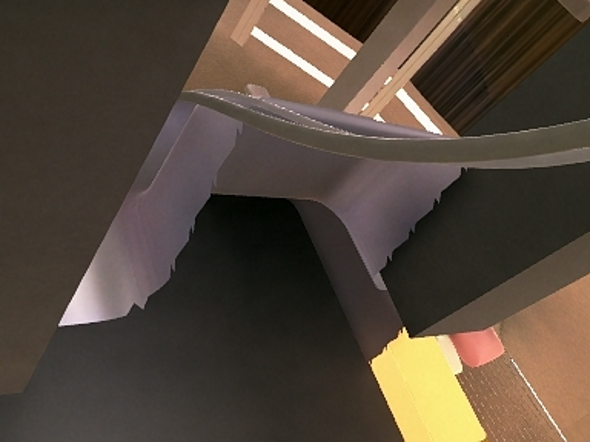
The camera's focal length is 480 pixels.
Looking at the spot at [295, 410] and the spot at [552, 266], the camera sits closer to the spot at [552, 266].
Going straight from the spot at [69, 272] to the spot at [536, 257] covers 36.7 centimetres.
Comparing the spot at [215, 352] with the spot at [80, 137], the object at greater depth is the spot at [215, 352].
In camera coordinates, the spot at [536, 14] has a depth of 127.0 centimetres.
The spot at [69, 272] sits 19.9 centimetres from the camera.
The distance from the camera to the spot at [536, 257] is 41.4 centimetres.
The distance of the spot at [80, 137] from the spot at [215, 352] is about 52.3 centimetres.
